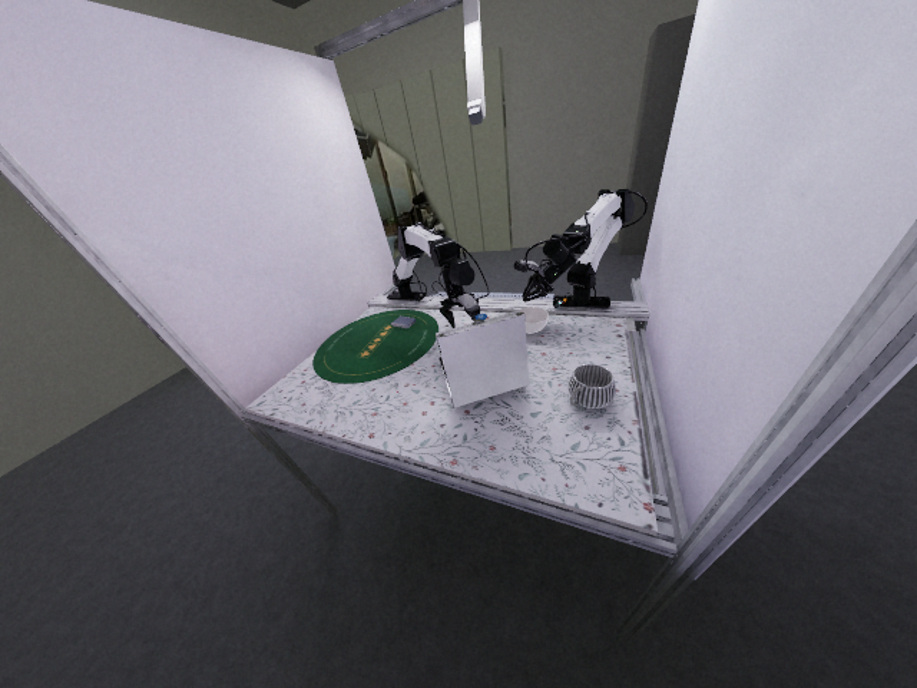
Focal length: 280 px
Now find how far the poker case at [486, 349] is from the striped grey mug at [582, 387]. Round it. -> Approximately 24 centimeters.
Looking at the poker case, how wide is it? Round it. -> That'd be about 22 centimeters.
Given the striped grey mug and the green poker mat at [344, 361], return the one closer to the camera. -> The striped grey mug is the nearer one.
